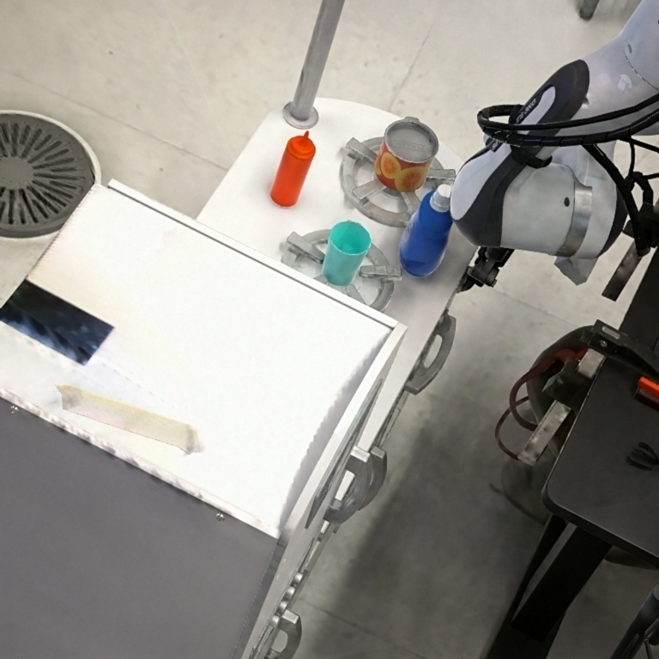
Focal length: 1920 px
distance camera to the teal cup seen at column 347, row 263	7ft
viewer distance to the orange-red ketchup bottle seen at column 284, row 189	7ft
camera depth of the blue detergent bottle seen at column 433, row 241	7ft
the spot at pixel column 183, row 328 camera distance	5ft
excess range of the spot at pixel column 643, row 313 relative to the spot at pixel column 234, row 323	1ft
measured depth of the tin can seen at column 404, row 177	7ft
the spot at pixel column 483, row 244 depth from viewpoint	7ft
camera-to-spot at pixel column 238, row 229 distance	7ft
